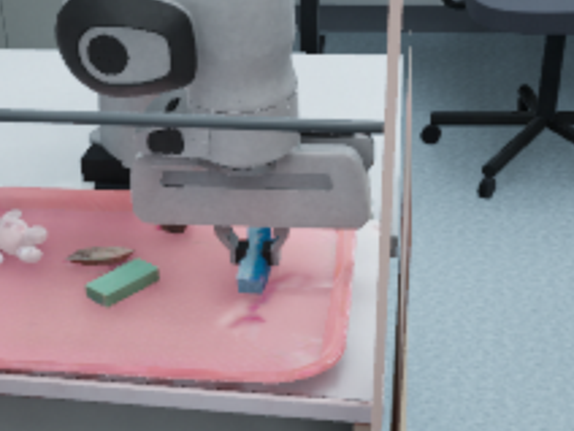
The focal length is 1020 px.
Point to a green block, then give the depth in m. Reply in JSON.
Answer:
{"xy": [136, 280], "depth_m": 0.889}

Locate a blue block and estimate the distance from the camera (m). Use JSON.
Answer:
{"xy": [253, 264], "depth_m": 0.882}

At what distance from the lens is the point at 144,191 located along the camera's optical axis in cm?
84.9

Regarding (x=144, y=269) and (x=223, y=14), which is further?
(x=144, y=269)

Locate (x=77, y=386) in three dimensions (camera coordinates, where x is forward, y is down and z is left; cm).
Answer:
(79.2, 13.5, 16.6)

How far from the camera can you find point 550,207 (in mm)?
2635

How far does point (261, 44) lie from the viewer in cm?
74.8

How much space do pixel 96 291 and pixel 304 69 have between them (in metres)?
0.674

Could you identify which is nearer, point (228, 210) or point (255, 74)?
point (255, 74)

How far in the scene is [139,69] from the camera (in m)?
0.749

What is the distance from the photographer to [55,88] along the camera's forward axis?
141.2 centimetres

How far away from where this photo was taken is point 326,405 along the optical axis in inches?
30.28

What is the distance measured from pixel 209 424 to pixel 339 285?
0.170 metres

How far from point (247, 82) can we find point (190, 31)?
57 millimetres

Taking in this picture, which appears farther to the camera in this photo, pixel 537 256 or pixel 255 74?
pixel 537 256

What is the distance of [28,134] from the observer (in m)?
1.271

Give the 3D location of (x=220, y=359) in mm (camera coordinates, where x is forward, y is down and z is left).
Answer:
(806, 114, 53)

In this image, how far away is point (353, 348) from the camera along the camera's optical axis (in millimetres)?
829

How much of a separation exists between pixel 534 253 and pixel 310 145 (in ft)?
5.610
